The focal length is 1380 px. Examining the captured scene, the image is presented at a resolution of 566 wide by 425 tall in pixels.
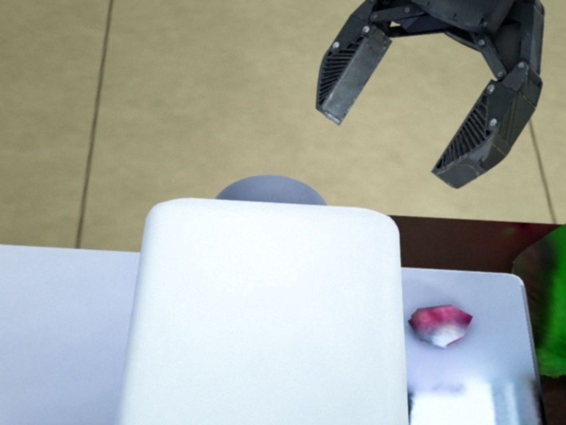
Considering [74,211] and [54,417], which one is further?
[74,211]

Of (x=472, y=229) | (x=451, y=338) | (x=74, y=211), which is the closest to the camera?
(x=451, y=338)

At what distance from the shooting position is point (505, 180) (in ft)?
7.98

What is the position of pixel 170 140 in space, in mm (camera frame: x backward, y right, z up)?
(-2467, -201, 128)

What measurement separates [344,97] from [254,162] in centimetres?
148.8

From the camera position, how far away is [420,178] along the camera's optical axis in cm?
242.2

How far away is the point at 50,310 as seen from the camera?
1.03 metres

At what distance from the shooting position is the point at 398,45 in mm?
2727

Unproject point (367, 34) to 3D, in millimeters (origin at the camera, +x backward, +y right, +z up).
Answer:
(-937, 57, 120)

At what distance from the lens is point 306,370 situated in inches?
26.68

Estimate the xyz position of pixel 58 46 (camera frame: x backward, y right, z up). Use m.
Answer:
(-2.664, -0.433, 0.318)

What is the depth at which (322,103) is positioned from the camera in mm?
942

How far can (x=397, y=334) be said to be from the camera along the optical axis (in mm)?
702

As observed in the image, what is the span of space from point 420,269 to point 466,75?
162.6 centimetres

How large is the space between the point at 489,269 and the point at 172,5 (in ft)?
5.24

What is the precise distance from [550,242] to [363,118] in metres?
1.26

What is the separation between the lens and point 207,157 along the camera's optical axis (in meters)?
2.44

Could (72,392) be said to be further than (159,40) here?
No

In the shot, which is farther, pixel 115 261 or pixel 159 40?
pixel 159 40

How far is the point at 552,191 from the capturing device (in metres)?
2.42

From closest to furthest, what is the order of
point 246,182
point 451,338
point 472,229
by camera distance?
1. point 246,182
2. point 451,338
3. point 472,229

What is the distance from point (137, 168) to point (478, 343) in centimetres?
144.2

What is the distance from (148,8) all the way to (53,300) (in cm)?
180.5
